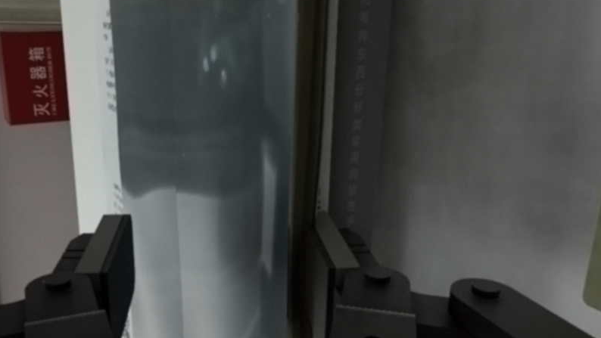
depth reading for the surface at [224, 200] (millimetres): 155
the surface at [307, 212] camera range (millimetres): 144
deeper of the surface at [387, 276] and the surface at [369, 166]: surface at [369, 166]
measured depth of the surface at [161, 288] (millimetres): 224
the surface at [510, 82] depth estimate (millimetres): 162
